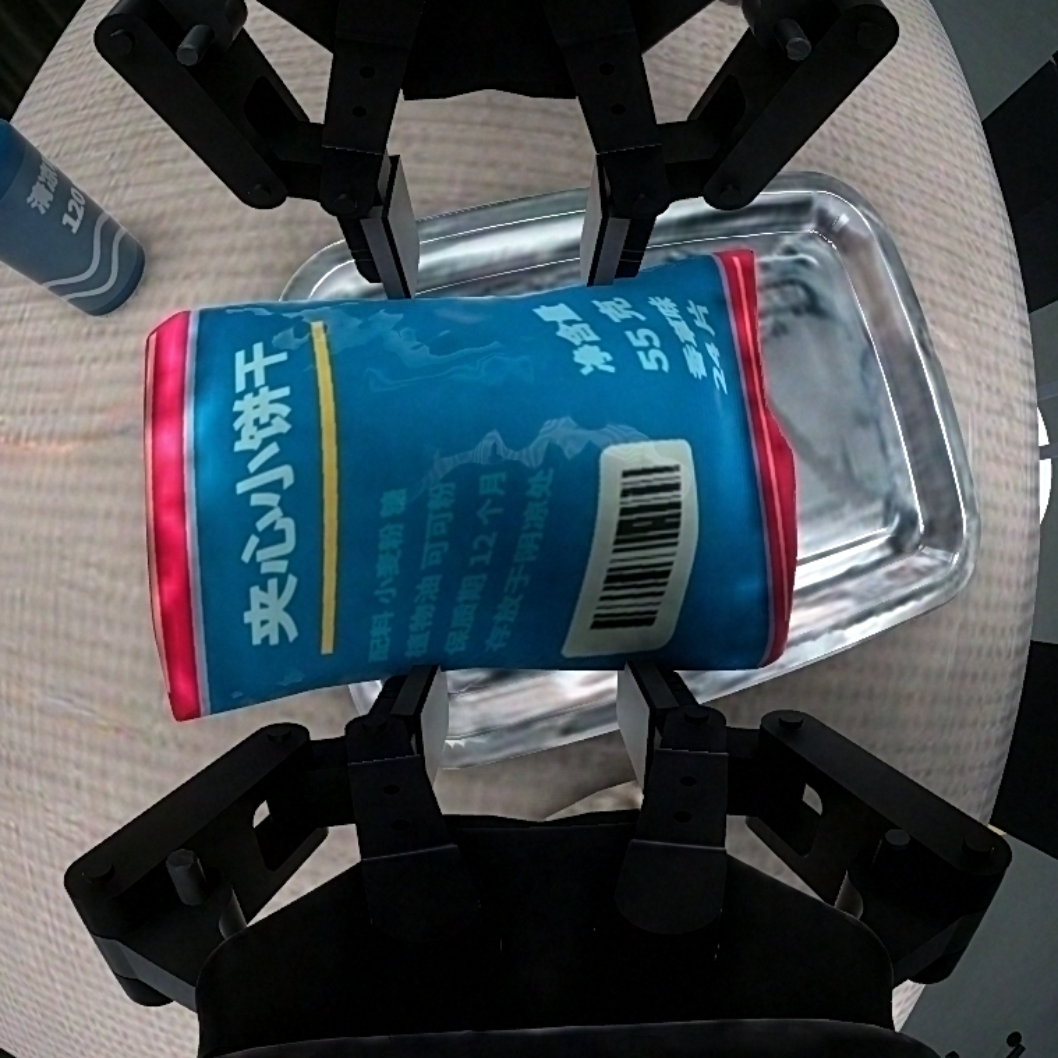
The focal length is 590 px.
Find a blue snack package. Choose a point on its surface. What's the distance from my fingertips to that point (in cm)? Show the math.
Where the fingertips would meet: at (532, 693), depth ~ 14.9 cm
Blue snack package: at (633, 484), depth ~ 12.0 cm
Forward = object depth - fingertip depth = 12.0 - 14.9 = -2.9 cm
Right of the fingertips ~ 2.0 cm
Down from the fingertips ~ -5.3 cm
Distance = sqrt(forward**2 + right**2 + down**2) = sqrt((-2.9)**2 + 2.0**2 + (-5.3)**2) = 6.4 cm
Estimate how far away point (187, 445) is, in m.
0.15
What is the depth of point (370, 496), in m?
0.12
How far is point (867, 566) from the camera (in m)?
0.20
